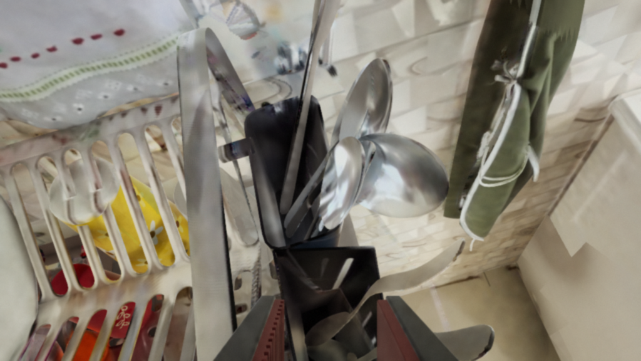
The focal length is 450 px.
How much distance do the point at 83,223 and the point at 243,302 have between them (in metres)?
0.192

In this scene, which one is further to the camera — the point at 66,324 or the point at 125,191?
the point at 66,324

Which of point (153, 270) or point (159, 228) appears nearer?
point (153, 270)

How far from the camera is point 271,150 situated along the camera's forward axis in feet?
1.328

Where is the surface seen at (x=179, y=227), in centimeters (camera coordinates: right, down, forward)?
(-14.9, 4.9, 47.7)

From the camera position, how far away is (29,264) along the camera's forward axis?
0.390 m

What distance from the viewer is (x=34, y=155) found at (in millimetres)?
389

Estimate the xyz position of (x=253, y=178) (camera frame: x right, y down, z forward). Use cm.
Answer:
(-4.9, -0.1, 33.2)

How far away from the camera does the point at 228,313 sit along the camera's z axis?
0.216m

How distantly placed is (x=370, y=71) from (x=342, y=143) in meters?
0.042

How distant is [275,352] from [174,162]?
0.292m

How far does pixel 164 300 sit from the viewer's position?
0.355 metres

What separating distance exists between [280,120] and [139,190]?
0.509 ft

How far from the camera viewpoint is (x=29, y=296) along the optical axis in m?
0.381

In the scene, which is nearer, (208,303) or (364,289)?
(208,303)

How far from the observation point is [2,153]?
15.70 inches

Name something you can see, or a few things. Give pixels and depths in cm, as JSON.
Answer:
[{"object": "long metal utensil", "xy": [330, 5], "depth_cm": 30.2}, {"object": "cutlery", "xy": [350, 178], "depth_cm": 23.5}]

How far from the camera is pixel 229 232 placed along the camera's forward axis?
0.377 metres
